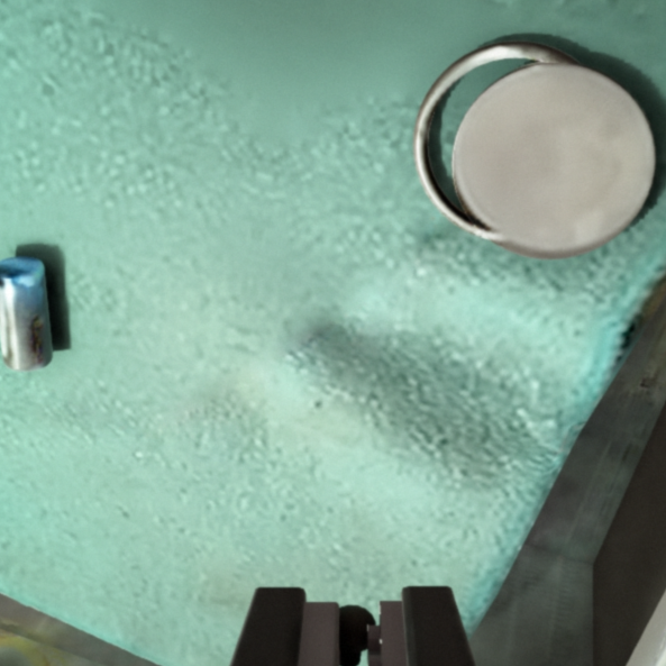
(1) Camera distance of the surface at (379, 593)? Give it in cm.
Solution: 23.5 centimetres
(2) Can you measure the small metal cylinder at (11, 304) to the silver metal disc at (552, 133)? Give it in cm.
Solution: 13.0 centimetres
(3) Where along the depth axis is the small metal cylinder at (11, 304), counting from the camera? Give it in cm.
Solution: 20.7 centimetres
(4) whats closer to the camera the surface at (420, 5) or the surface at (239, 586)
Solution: the surface at (420, 5)
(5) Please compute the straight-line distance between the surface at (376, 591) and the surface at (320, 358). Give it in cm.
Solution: 7.2 centimetres
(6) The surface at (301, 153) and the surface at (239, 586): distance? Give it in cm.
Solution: 13.0 centimetres
